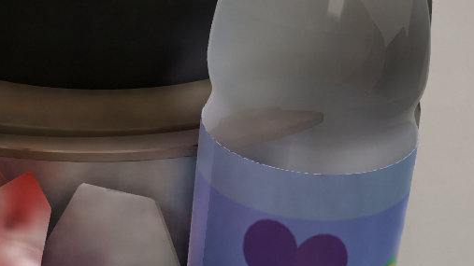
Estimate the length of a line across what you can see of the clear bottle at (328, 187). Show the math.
Physical span ≈ 6.1 cm
Opposite edges: (195, 174), (409, 196)
Span in the image = sqrt((409 - 195)^2 + (196 - 174)^2) = 215 px
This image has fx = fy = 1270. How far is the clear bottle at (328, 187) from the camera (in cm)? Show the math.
Distance from the camera = focal length * physical span / span in the image = 1270 * 6.1 / 215 = 36.0 cm
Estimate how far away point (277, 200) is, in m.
0.343
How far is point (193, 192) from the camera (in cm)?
38.2
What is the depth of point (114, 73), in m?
0.393
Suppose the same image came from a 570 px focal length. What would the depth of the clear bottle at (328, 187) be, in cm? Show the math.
Distance from the camera = focal length * physical span / span in the image = 570 * 6.1 / 215 = 16.2 cm
